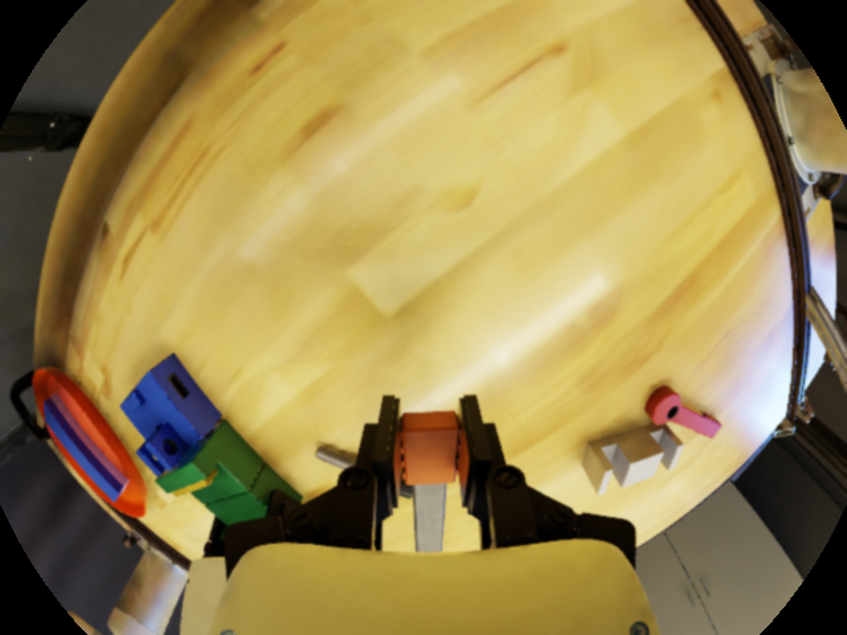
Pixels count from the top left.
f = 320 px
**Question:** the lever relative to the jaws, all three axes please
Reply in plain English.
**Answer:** I'd say 7.8 inches right, 2.0 inches down and 1.8 inches forward.

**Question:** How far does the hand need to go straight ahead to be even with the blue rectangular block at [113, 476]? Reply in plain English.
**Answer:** Approx. 1.3 inches.

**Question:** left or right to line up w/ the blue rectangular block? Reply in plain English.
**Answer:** Hmm, left.

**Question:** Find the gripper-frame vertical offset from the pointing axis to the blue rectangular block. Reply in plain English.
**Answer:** Should be 7.2 inches down.

